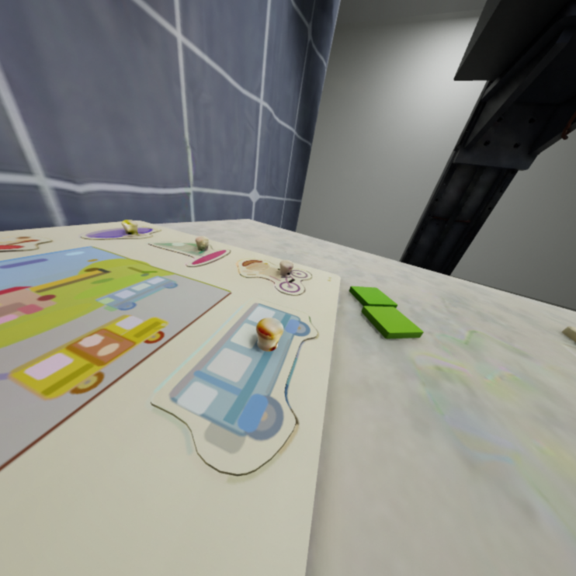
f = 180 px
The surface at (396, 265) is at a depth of 24.0 centimeters.
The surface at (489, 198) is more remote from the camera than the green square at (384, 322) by 35.8 centimeters.
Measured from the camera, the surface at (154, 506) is 3.4 centimeters away.
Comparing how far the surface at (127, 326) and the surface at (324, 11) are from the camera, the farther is the surface at (324, 11).
